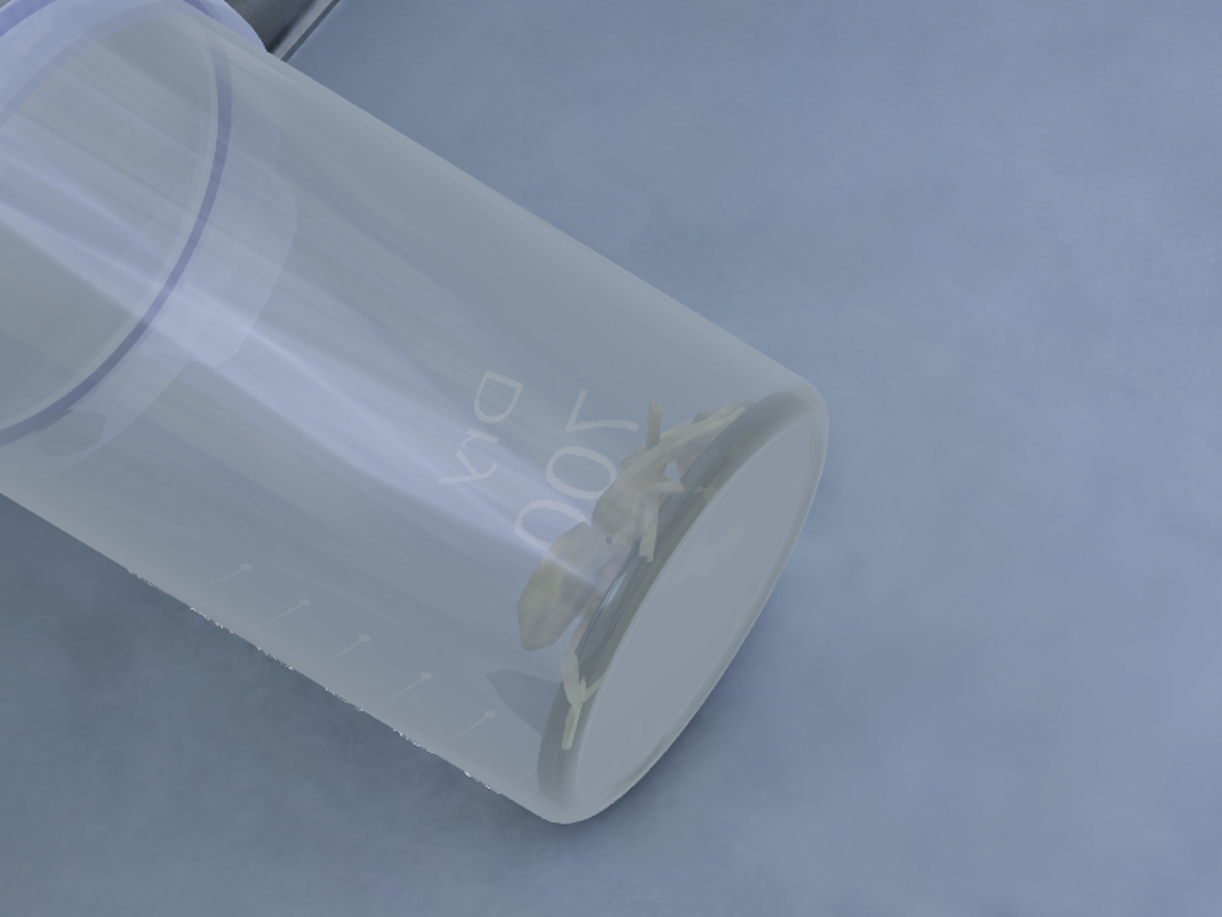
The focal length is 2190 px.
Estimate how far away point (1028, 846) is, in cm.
39.9
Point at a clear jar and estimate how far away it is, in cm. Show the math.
Position in the image: (564, 472)
Edge pixels: (190, 607), (446, 160)
Size in pixels = √((446 - 190)² + (607 - 160)²) = 515 px
True size ≈ 8.5 cm
Depth = focal length × true size / size in pixels = 2190 × 8.5 / 515 = 36.1 cm
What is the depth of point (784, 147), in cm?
54.6
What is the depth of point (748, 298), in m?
0.500
